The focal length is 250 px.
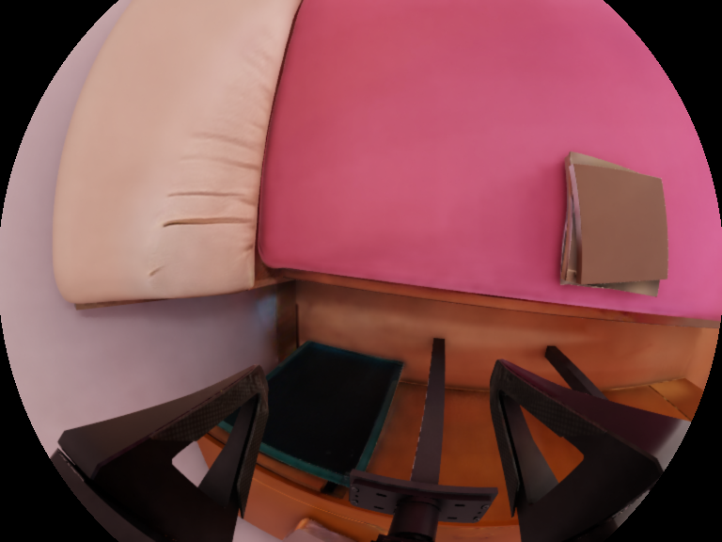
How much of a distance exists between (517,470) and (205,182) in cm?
52.0

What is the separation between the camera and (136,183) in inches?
11.12

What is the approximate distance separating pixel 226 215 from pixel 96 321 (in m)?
0.368

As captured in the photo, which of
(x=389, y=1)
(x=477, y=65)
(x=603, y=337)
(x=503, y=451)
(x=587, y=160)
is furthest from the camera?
(x=603, y=337)

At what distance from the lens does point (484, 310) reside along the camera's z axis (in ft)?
2.675

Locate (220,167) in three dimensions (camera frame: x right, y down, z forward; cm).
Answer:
(-26.4, -19.5, 39.1)

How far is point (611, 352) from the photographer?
634 millimetres

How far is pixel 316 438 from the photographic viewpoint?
0.529 meters

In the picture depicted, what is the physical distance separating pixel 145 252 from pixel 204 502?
1.431 ft

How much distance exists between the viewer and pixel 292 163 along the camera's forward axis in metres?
0.460

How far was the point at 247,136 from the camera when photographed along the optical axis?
426 mm

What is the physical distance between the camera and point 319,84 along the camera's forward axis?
42.7 cm

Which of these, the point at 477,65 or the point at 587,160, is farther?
the point at 477,65

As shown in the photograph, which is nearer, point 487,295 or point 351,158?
point 351,158

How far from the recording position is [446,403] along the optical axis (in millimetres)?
765

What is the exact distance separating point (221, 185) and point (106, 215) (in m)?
0.225

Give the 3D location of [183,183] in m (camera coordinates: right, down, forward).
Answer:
(-0.313, -0.154, 0.347)
